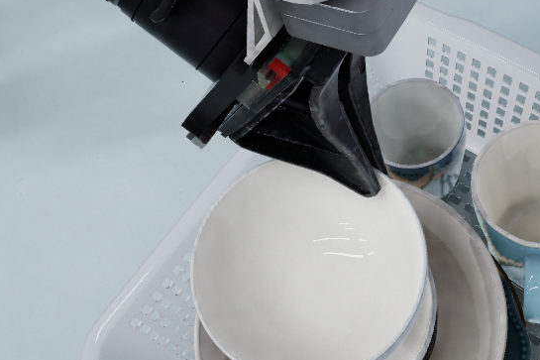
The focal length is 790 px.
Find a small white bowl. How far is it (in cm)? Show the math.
Pixel: (301, 289)
Opposite edges: (190, 265), (426, 284)
Apparent span = sqrt((426 - 190)^2 + (284 - 265)^2) = 237 px
Real span: about 12.0 cm
Depth = focal length * real span / apparent span = 790 * 12.0 / 237 = 40.0 cm
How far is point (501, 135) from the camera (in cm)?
48.6
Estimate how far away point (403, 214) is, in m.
0.406
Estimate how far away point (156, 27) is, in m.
0.346
